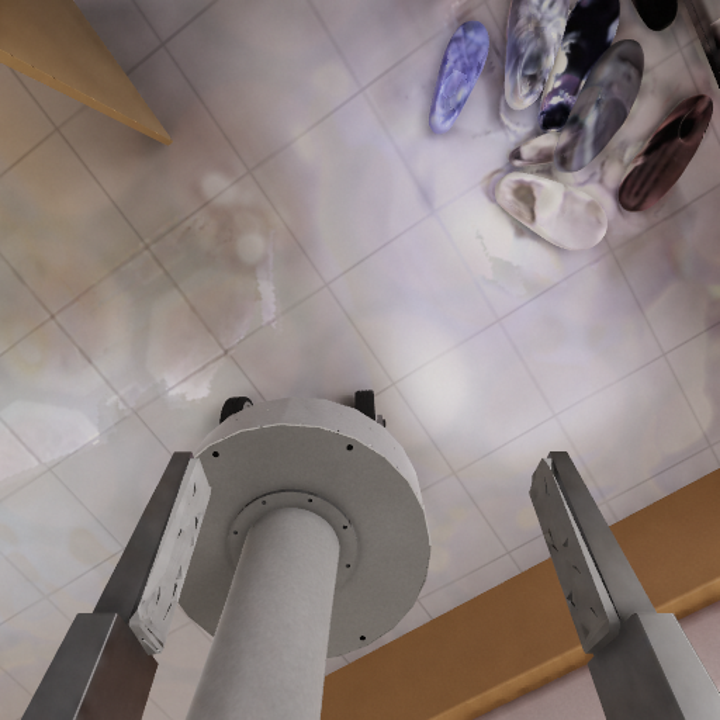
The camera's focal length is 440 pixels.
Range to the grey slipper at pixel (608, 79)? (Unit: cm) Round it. around 88 cm
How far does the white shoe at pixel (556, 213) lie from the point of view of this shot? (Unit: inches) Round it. around 38 in
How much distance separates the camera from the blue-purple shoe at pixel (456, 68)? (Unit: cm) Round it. around 89 cm
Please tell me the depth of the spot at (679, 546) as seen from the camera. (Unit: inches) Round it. around 42 in
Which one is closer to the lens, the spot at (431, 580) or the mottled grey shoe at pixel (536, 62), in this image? the mottled grey shoe at pixel (536, 62)
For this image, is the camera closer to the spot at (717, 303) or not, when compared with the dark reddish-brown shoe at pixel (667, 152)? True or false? false
